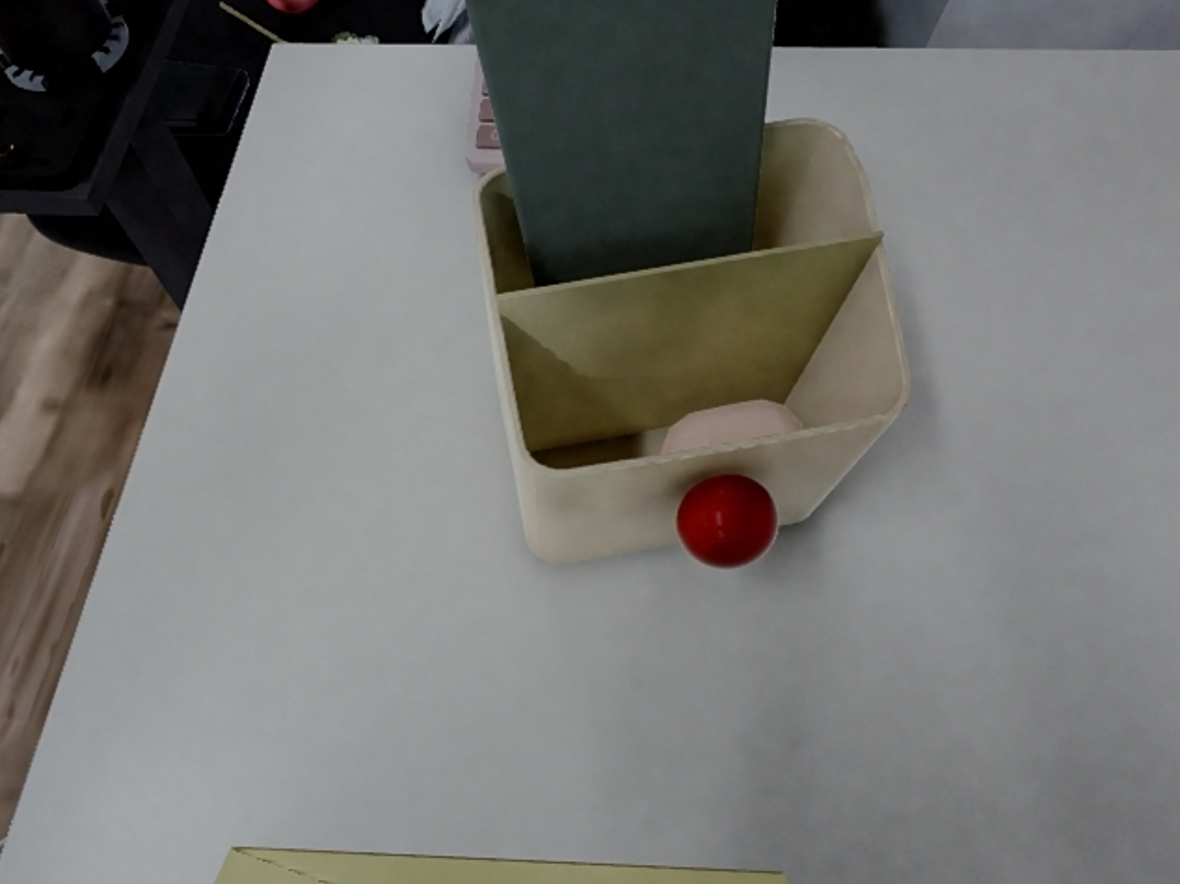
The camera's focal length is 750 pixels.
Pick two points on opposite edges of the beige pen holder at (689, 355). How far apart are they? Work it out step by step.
Physical span: about 12.6 cm
Edges: (496, 388), (900, 320)
Apparent span = sqrt((900 - 496)^2 + (388 - 320)^2) = 410 px
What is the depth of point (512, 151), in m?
0.226
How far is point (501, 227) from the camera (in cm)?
26.2
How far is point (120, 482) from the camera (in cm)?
121.1
